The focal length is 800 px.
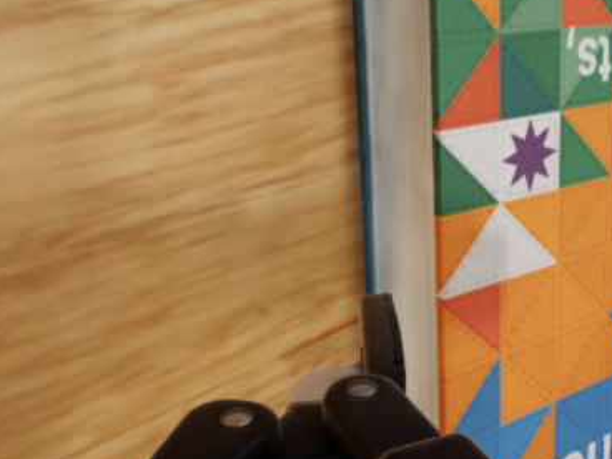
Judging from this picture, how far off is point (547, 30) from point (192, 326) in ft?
0.35

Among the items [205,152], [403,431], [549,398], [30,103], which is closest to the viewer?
[403,431]

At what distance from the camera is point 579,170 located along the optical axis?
7.78 inches

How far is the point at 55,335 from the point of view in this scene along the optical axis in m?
0.17

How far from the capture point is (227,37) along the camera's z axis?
177mm

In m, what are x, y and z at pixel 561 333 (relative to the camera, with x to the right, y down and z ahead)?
(0.067, 0.027, 0.207)

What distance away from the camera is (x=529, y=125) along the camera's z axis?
0.607 ft

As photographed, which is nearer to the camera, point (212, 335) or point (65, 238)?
point (65, 238)

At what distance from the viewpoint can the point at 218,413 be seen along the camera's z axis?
11.6 cm

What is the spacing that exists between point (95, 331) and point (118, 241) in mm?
20

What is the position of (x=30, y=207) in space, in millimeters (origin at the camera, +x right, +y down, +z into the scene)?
(-55, -5, 163)

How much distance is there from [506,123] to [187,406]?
0.10 m

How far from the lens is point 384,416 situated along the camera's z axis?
11.0 cm

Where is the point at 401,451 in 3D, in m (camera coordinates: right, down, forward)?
(0.011, 0.026, 0.095)

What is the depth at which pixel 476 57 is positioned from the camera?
17.2 cm

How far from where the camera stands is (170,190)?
0.18 metres

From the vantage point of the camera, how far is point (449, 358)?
0.19 m

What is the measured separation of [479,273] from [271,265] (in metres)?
0.05

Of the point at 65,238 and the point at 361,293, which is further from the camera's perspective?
the point at 361,293

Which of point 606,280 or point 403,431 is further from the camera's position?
point 606,280

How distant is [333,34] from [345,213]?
0.04 metres

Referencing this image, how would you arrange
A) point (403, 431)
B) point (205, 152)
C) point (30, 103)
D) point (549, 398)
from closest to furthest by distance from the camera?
point (403, 431) < point (30, 103) < point (205, 152) < point (549, 398)

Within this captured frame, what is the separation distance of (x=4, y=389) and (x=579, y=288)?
0.14 m
